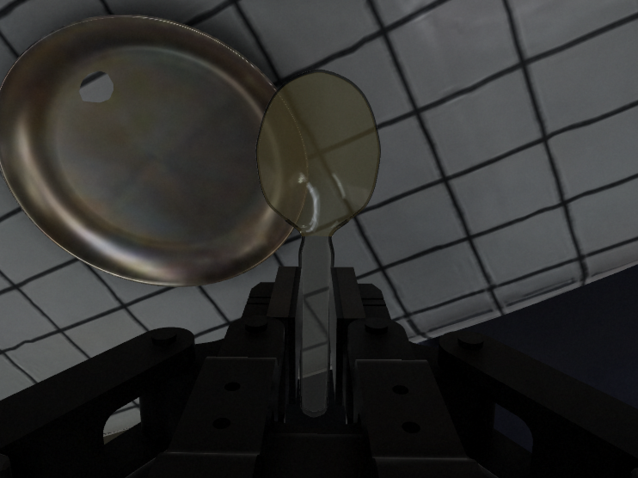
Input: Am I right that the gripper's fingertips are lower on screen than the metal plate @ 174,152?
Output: yes
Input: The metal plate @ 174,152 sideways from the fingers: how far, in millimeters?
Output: left 66 millimeters
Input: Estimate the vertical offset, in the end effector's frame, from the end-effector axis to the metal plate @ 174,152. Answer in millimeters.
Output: up 30 millimeters
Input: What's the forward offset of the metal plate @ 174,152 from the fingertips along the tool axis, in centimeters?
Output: approximately 10.3 centimeters
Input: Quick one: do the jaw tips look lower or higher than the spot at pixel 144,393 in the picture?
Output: higher
